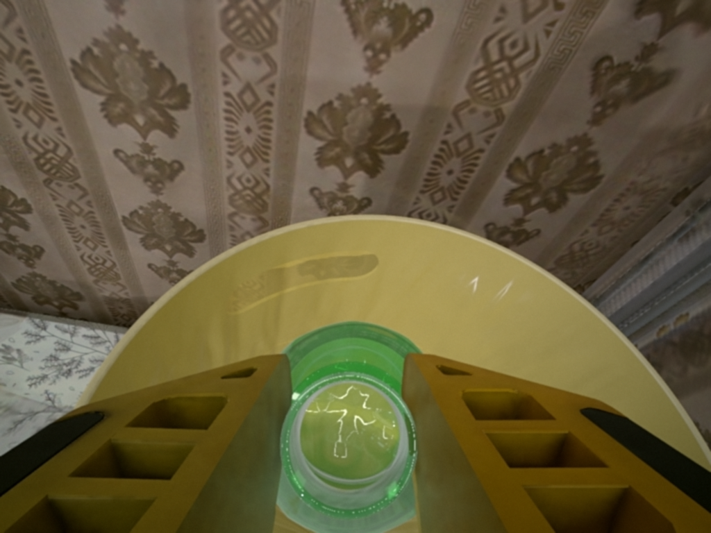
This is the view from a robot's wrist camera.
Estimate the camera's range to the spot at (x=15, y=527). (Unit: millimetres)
37
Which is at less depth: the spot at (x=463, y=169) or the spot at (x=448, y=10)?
spot at (x=448, y=10)
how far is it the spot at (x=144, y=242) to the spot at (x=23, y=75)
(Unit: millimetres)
154
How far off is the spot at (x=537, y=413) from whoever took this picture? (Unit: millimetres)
61
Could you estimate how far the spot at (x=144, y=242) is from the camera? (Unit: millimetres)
379
